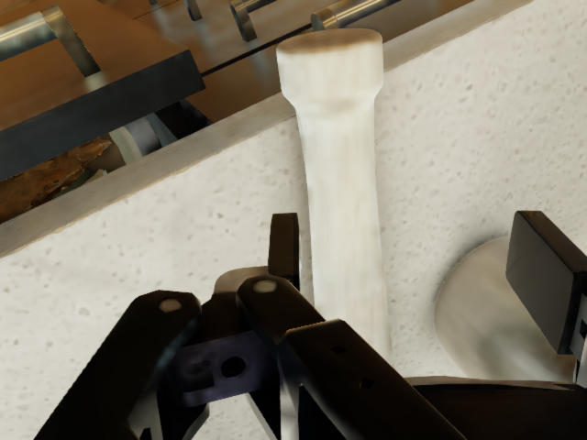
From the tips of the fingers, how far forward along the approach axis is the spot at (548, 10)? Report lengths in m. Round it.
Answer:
0.15
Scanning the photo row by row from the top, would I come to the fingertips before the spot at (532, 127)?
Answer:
No
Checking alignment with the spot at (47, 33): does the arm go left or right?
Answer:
left
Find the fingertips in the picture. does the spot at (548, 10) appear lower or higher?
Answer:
Higher
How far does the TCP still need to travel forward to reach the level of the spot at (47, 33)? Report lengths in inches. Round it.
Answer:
5
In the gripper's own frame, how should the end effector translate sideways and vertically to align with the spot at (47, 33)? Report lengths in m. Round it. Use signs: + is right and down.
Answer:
(-0.14, -0.04)
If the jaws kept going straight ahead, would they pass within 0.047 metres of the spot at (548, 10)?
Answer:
No
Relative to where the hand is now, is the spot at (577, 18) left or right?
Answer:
right
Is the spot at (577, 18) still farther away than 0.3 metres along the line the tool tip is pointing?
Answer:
No
